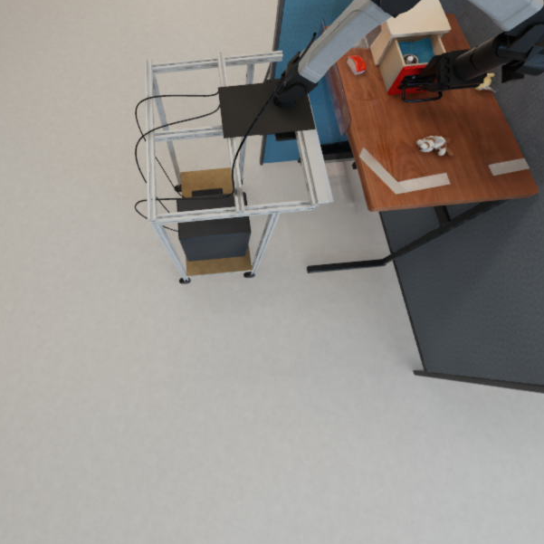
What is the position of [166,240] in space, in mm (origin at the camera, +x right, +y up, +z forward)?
(-305, 93, 874)

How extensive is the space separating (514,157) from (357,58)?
459 mm

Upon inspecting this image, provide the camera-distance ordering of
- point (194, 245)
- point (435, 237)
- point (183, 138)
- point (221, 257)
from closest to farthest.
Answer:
1. point (183, 138)
2. point (194, 245)
3. point (435, 237)
4. point (221, 257)

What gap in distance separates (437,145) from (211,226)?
0.670 metres

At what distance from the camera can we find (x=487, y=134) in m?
0.915

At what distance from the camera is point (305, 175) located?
2.654 ft

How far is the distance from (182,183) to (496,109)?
1110 millimetres

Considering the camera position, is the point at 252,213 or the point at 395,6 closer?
the point at 395,6

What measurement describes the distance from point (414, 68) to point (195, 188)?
933mm

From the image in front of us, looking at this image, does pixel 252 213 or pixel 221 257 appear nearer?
pixel 252 213

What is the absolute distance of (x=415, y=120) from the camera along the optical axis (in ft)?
2.946

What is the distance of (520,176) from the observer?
0.897 meters

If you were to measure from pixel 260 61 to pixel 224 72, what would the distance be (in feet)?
0.434

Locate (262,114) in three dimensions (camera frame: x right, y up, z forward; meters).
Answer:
(-0.030, 0.411, 0.809)

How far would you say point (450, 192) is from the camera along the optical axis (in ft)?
2.827

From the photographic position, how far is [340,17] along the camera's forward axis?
0.616 meters

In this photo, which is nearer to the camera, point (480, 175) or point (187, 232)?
point (480, 175)

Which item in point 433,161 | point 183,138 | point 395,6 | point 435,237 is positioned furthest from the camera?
point 435,237

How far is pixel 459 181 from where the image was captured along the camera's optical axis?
2.861ft

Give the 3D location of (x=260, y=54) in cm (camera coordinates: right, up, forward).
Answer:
(-3.9, 63.6, 88.5)

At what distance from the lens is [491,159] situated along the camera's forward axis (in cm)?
89.8

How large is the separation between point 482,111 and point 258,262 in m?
0.798

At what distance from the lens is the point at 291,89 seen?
74.1cm
